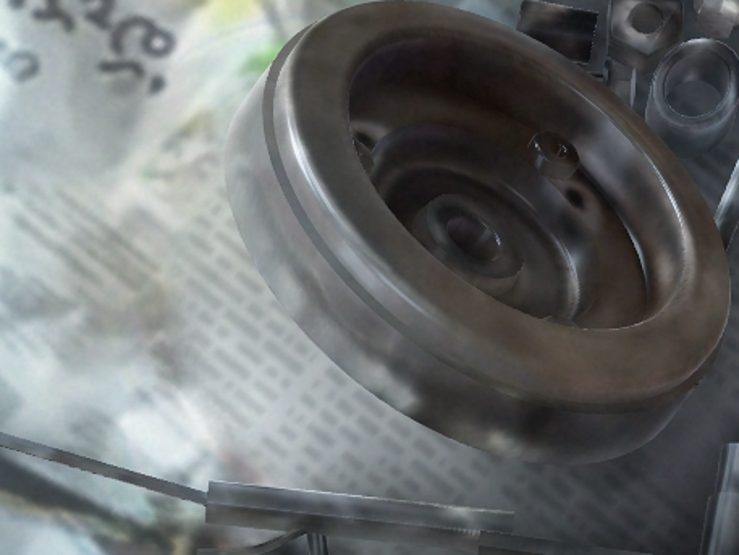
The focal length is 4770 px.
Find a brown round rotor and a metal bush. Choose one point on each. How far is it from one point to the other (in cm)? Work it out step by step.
Brown round rotor: pixel (544, 305), depth ≈ 101.1 cm
Metal bush: pixel (720, 59), depth ≈ 105.8 cm
Gap across the image ≈ 6.6 cm
Depth gap = 105.8 − 101.1 = 4.7 cm
Distance = √(gap across the image² + depth gap²) = √(6.6² + 4.7²) = 8.1 cm
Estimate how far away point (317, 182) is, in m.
0.962
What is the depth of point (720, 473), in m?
1.019
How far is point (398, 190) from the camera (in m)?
1.012
